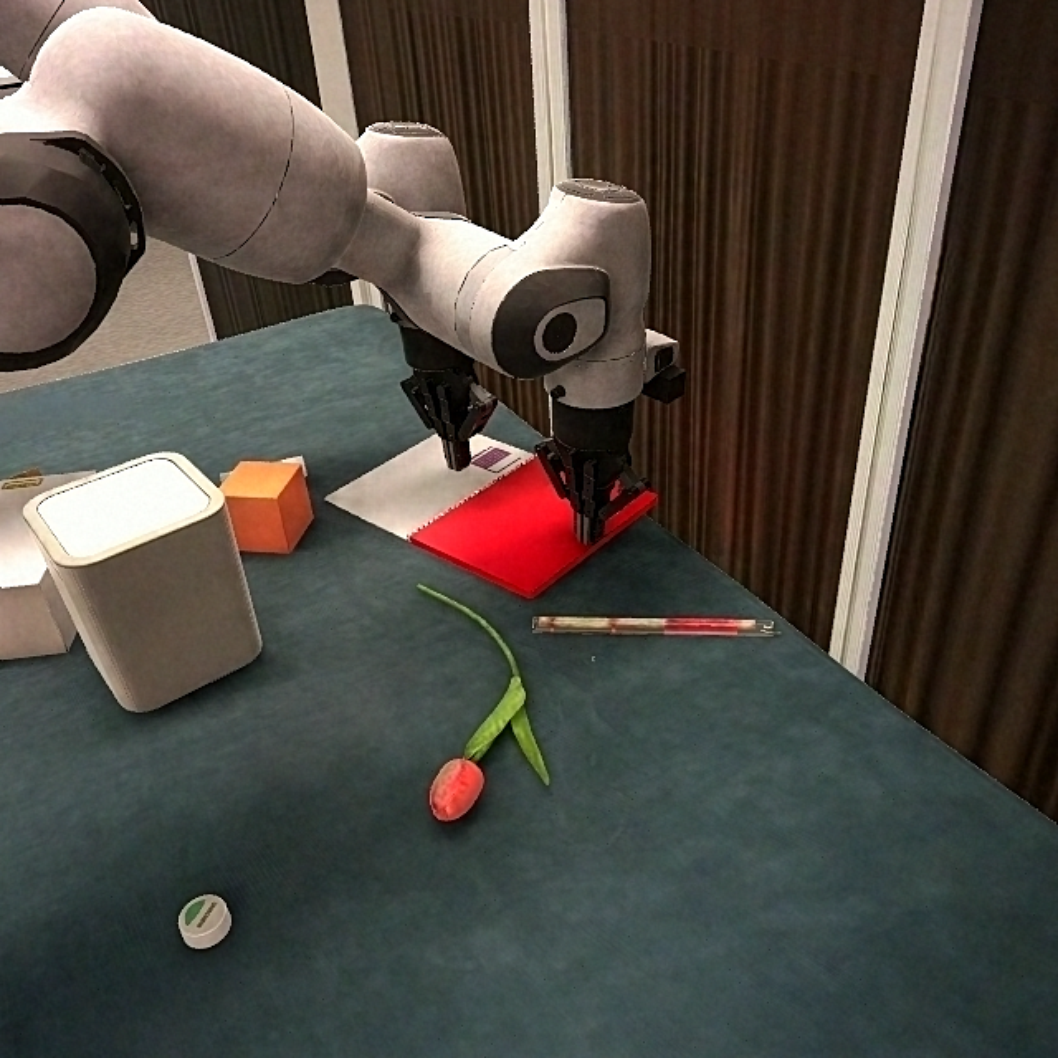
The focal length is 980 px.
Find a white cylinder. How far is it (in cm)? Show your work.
Location: (199, 921)
Edge pixels: (195, 897), (214, 945)
Apparent size = √((214 - 195)² + (945 - 897)²) = 52 px
Real size ≈ 3.4 cm
Distance = focal length · real size / apparent size = 980 · 3.4 / 52 = 64.1 cm
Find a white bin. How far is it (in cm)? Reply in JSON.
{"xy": [123, 562], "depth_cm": 75.2}
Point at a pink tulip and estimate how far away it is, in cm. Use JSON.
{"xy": [453, 799], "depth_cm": 69.7}
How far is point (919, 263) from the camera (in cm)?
75.9
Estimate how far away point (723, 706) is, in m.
0.79
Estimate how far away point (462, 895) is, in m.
0.66
